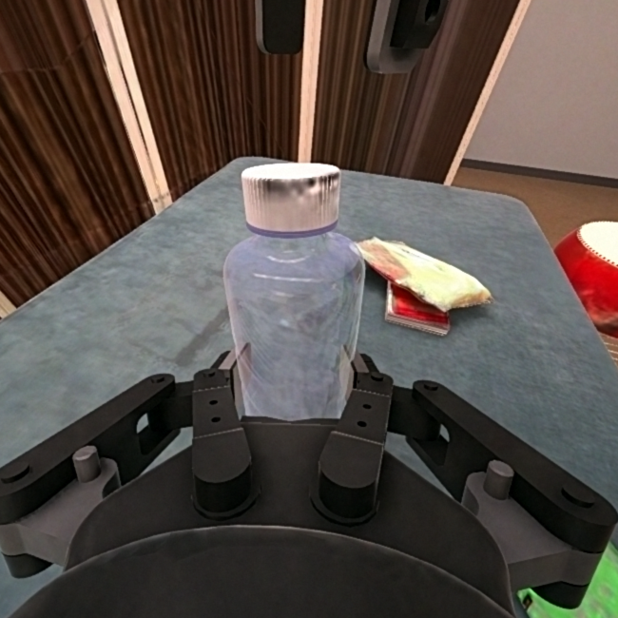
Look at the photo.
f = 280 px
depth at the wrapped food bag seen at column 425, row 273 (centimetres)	36.5
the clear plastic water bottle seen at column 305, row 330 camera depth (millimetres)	91
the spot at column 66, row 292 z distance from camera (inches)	13.8
